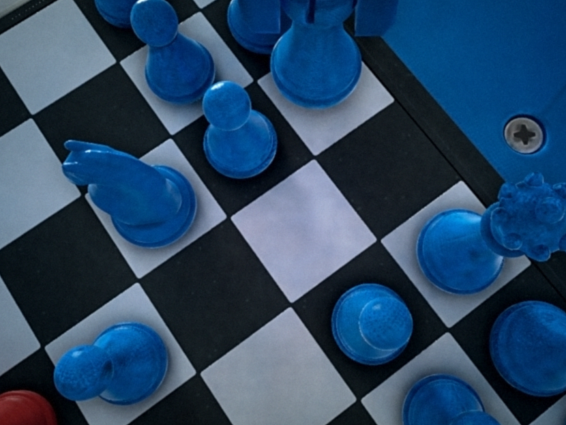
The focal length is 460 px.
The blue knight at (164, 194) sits 3.1 inches from the camera.
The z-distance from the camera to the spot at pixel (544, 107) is 4.0 inches.
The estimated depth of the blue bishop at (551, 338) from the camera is 2.9 inches.
